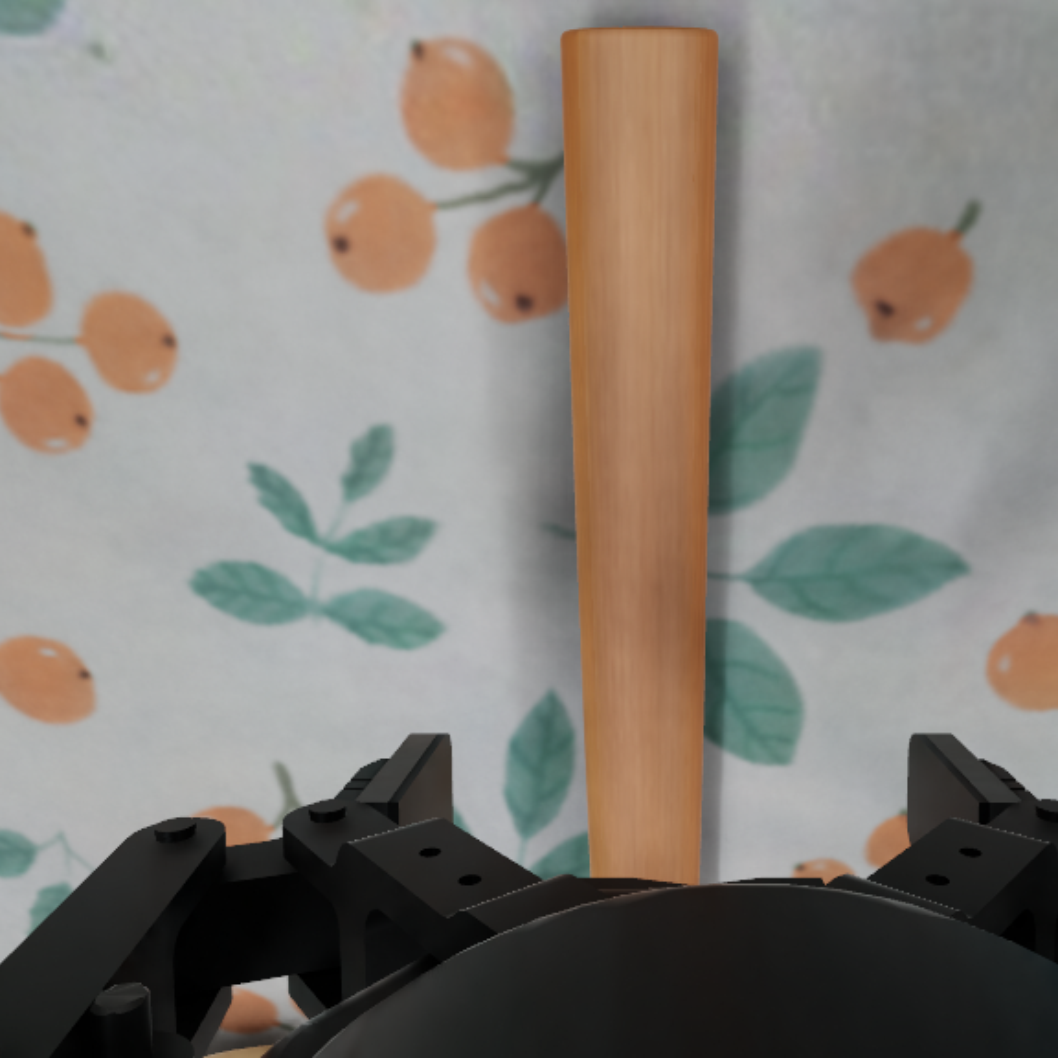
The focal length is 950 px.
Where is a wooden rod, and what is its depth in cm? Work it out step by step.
Position in the image: (647, 520)
Opposite edges: (573, 455), (709, 455)
Size in pixels = 709 − 573 = 136 px
True size ≈ 2.6 cm
Depth = focal length × true size / size in pixels = 950 × 2.6 / 136 = 18.2 cm
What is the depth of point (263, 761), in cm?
23.7
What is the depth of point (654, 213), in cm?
15.7
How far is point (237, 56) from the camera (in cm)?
17.0
